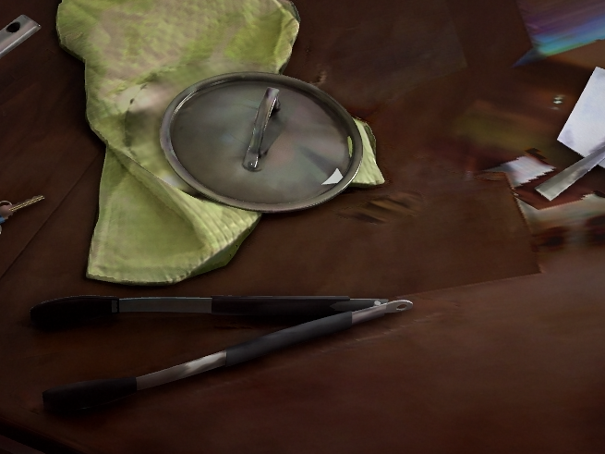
What's the z-distance of the yellow green towel located at x=153, y=45 from the camera? Measure in inches. Roughly is fine. About 45 inches from the camera.
Next: depth of point x=423, y=12 minus depth of the steel pot lid located at x=286, y=131. Measure in inches. Roughly is fine. Depth difference is 7 inches.
Please report how much more distance separates the camera from point x=233, y=51 than from point x=56, y=301. Measure in inches. Roughly is fine. Point x=233, y=51 is farther by 10 inches.
What's the depth of point x=550, y=84 in this frame? Measure in inches. Roughly is fine. That's 47 inches.
What depth does the camera see point x=531, y=327 at? Measure in inches. Roughly is fine. 37 inches or so.
Give me the depth of point x=560, y=85. Measure in inches. Roughly is fine. The depth is 47 inches.
the camera and point x=352, y=23 less than 74 inches apart? Yes
